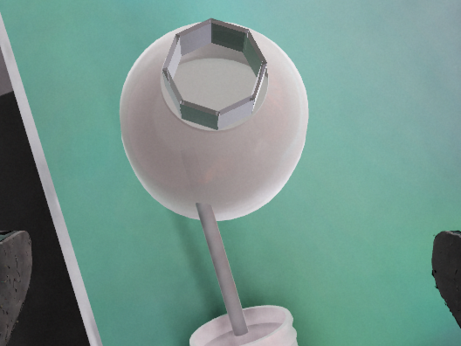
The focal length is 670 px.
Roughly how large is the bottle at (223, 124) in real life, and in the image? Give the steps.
True size ≈ 6.2 cm
Edge pixels: (122, 90), (301, 150)
Size in the image = √((301 - 122)² + (150 - 90)²) = 189 px
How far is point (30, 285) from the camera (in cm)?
68.8
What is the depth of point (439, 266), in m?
0.135
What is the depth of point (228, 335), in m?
0.241
